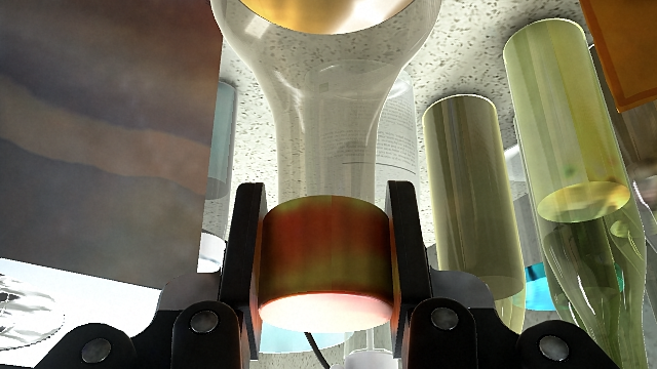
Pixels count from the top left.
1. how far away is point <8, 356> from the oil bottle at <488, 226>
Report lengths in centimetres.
31.8 cm
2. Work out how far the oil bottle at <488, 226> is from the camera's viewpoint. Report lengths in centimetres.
43.3 cm
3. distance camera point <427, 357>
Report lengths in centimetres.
10.1 cm
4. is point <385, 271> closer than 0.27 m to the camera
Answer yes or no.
yes
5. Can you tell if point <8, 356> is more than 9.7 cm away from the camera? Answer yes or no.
yes
